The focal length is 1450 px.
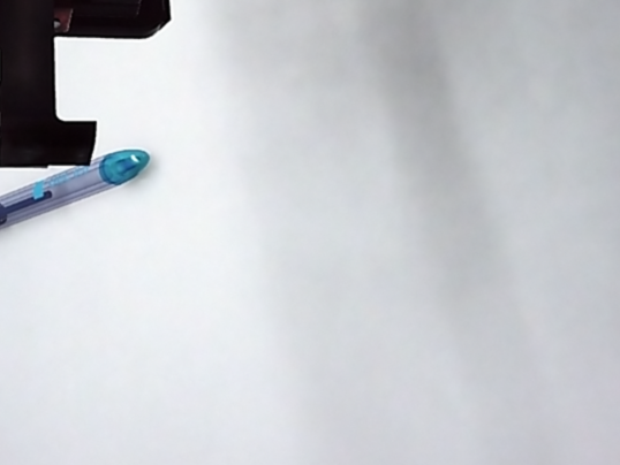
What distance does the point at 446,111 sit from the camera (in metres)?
0.365

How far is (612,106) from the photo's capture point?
33.3 centimetres

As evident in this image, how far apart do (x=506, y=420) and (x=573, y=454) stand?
0.019 m

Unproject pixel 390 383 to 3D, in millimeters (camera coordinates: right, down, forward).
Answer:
(19, 37, 359)

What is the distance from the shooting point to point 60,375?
1.461 feet

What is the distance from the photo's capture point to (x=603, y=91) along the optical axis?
1.101 feet

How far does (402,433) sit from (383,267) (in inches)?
1.66

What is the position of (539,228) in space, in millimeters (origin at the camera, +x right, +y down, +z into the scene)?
(53, -1, 340)

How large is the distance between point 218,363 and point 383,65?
0.093m

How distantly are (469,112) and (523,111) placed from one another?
0.016 m

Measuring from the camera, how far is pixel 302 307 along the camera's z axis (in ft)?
1.259

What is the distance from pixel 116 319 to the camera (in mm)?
433

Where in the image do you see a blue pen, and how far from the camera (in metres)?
(112,167), 0.434 metres

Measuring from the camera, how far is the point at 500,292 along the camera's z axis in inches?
13.51

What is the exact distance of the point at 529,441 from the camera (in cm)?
33.0
